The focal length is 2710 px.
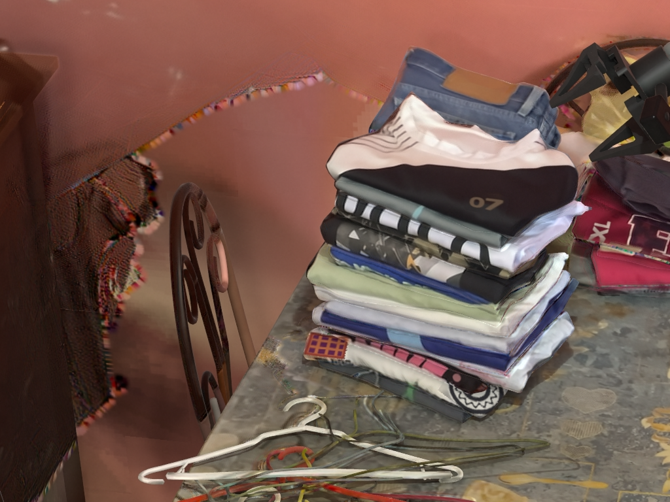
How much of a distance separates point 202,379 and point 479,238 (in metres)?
0.465

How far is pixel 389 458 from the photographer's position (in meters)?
3.295

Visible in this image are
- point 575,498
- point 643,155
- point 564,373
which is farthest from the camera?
point 643,155

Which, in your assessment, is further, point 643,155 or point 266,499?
point 643,155

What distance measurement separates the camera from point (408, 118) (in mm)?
3426

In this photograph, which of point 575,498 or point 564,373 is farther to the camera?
point 564,373

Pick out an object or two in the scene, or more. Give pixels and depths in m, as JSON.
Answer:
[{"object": "chair", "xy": [205, 206], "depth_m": 3.712}, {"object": "red plastic hanger", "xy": [366, 495], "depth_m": 3.170}, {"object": "folded grey shirt", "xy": [353, 191], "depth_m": 3.337}, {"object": "white hanger", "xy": [233, 448], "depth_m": 3.304}, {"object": "dark patterned shirt", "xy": [377, 247], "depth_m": 3.334}]

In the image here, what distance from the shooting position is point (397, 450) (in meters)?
3.308

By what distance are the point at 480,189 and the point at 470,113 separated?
0.283 meters

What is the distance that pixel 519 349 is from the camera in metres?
3.339

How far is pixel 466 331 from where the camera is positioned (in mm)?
3326

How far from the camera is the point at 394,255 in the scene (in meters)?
3.323

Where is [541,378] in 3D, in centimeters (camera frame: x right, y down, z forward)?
(26.1, 16.1, 342.6)

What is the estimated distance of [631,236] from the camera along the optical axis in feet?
11.575

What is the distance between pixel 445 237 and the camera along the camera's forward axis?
3.285m

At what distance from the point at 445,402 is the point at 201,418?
0.326 metres

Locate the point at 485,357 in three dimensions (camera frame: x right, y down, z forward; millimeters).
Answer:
(185, 132, 3332)

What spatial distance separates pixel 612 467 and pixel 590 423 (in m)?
0.095
